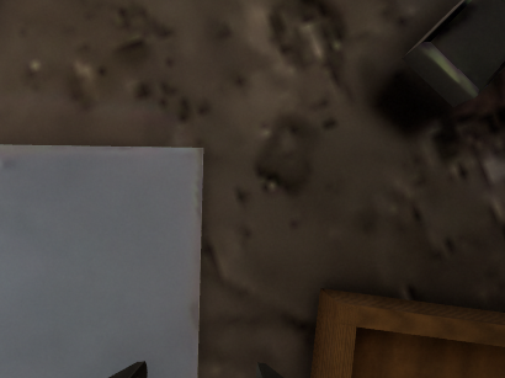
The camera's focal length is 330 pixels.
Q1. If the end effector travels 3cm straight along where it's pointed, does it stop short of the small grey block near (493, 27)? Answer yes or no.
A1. Yes

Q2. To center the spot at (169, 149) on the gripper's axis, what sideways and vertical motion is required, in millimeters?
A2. Left: 21mm / up: 67mm

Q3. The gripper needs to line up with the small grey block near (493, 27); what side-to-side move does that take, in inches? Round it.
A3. Right: 5in

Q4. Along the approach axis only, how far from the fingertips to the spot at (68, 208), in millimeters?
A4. 74mm

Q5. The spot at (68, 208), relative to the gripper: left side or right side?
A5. Left

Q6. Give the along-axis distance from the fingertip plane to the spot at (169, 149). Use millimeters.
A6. 75mm

